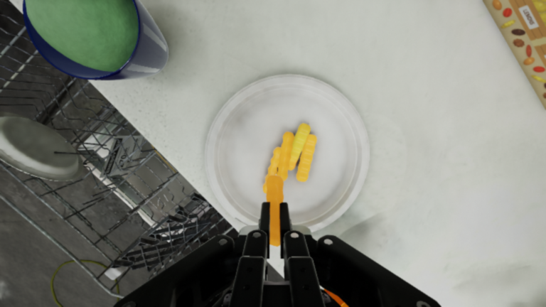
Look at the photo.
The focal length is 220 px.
Q: Pick the farther one: the toy fry near (x=304, y=155) or the white plate near (x=38, y=144). Answer in a sentence.
A: Between the toy fry near (x=304, y=155) and the white plate near (x=38, y=144), the more distant from the lens is the white plate.
Q: Pick the farther one: the spot at (x=502, y=153) or the spot at (x=195, y=13). Answer in a sentence.
A: Between the spot at (x=502, y=153) and the spot at (x=195, y=13), the more distant from the lens is the spot at (x=502, y=153).
Q: Pick the farther one: the spot at (x=530, y=138) or the spot at (x=6, y=99). Answer in a sentence.
A: Between the spot at (x=530, y=138) and the spot at (x=6, y=99), the more distant from the lens is the spot at (x=6, y=99).
Q: Pick the farther one: the spot at (x=180, y=60) or the spot at (x=130, y=50). Answer in a sentence.
A: Between the spot at (x=180, y=60) and the spot at (x=130, y=50), the more distant from the lens is the spot at (x=180, y=60).
